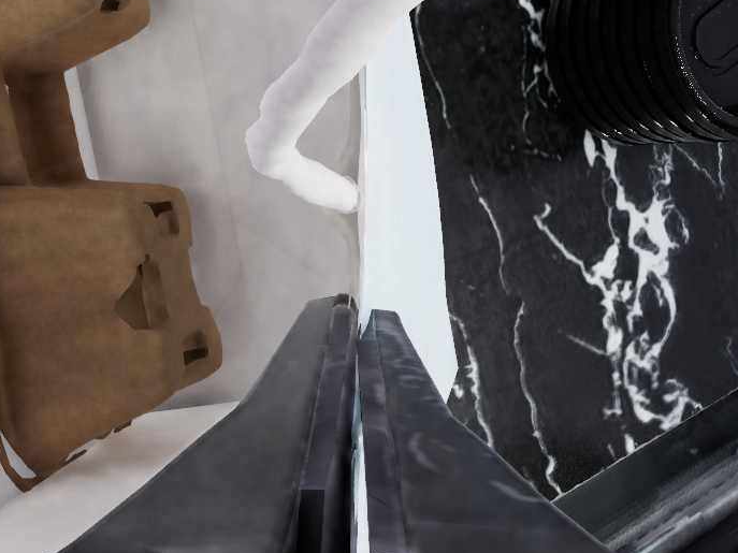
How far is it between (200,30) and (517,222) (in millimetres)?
181

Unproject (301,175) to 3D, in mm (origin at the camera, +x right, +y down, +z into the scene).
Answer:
(-7, -10, 121)

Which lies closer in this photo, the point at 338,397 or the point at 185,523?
the point at 185,523

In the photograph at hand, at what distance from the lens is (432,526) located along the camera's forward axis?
8.6 cm

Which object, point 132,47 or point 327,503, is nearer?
point 327,503

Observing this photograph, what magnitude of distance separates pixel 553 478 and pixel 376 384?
429mm

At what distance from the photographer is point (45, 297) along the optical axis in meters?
0.323

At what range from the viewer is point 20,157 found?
33.2 centimetres

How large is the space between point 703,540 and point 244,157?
31.6cm

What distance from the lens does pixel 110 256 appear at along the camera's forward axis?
1.061ft

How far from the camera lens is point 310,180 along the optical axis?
123 mm

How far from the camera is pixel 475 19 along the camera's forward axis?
515 millimetres

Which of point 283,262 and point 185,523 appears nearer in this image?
point 185,523

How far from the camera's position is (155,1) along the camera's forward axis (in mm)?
406

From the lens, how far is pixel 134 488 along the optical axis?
0.309 meters

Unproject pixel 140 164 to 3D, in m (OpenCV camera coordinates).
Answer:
(-0.079, -0.039, 0.412)

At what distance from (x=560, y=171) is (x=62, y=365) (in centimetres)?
28.4

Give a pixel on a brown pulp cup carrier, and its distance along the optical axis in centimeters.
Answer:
[84,364], 32.3 centimeters
